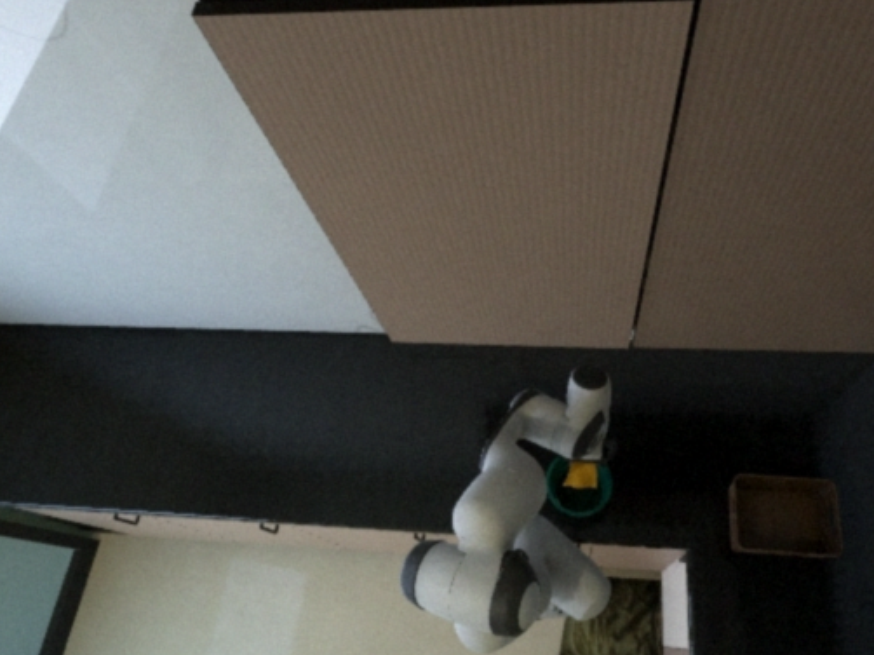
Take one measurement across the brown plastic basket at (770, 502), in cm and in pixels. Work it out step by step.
Actual size ≈ 19.3 cm
Edges: (783, 555), (787, 477)
Size in pixels = √((787 − 783)² + (555 − 477)²) = 78 px
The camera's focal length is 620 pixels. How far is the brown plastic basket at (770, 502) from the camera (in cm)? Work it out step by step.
Distance = focal length × actual size / size in pixels = 620 × 19.3 / 78 = 153.4 cm
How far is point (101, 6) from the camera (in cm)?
90.3
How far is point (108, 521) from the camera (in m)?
2.090
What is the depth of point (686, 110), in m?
0.620
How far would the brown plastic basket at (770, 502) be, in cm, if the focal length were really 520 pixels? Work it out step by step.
Distance = focal length × actual size / size in pixels = 520 × 19.3 / 78 = 128.7 cm
